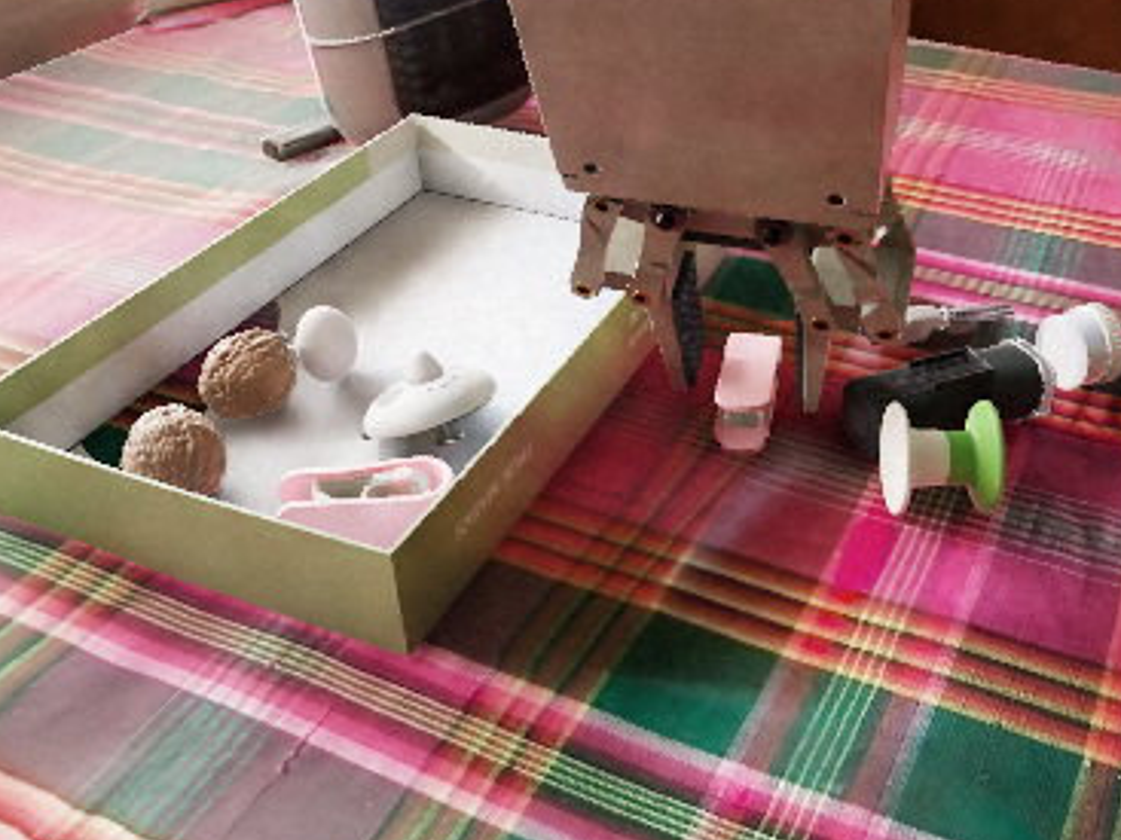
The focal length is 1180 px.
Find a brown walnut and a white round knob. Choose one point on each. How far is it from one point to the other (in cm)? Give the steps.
Brown walnut: pixel (245, 365), depth ≈ 38.1 cm
White round knob: pixel (328, 355), depth ≈ 40.3 cm
Difference across the image ≈ 2.0 cm
Depth difference = 40.3 - 38.1 = 2.2 cm
Distance = sqrt(difference across the image^2 + depth difference^2) = sqrt(2.0^2 + 2.2^2) = 3.0 cm
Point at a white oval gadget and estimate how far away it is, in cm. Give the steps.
Pixel: (398, 420)
Opposite edges: (396, 385), (463, 435)
Apparent size = sqrt((463 - 396)^2 + (435 - 385)^2) = 84 px
Actual size ≈ 2.8 cm
Depth = focal length * actual size / apparent size = 1180 * 2.8 / 84 = 39.3 cm
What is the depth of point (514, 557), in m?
0.348
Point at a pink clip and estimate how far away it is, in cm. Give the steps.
Pixel: (737, 410)
Opposite edges: (718, 389), (775, 398)
Apparent size = sqrt((775 - 718)^2 + (398 - 389)^2) = 58 px
Actual size ≈ 1.9 cm
Depth = focal length * actual size / apparent size = 1180 * 1.9 / 58 = 38.7 cm
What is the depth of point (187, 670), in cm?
31.2
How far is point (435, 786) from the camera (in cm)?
28.4
